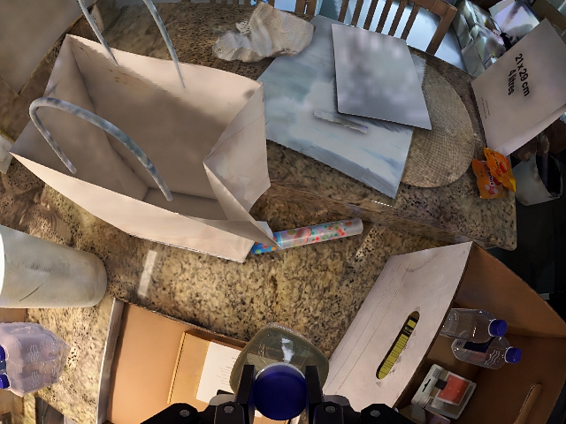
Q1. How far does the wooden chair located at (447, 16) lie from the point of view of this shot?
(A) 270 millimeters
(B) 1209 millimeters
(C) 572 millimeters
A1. C

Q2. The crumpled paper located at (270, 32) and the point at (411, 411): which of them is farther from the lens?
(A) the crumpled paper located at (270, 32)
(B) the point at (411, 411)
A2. A

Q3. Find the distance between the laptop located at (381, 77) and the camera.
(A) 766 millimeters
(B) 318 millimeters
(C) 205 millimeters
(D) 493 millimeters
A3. D

